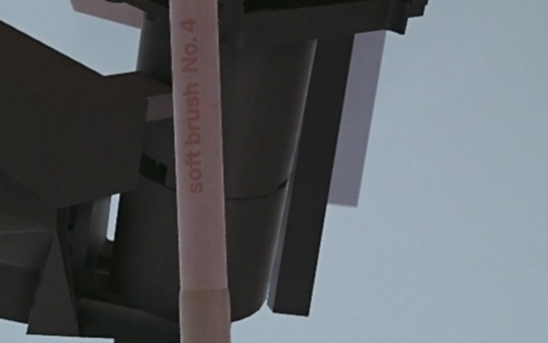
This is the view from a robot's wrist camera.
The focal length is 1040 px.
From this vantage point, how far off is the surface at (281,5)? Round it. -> 31cm
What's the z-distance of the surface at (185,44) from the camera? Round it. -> 16cm
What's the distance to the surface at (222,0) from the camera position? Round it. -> 28cm
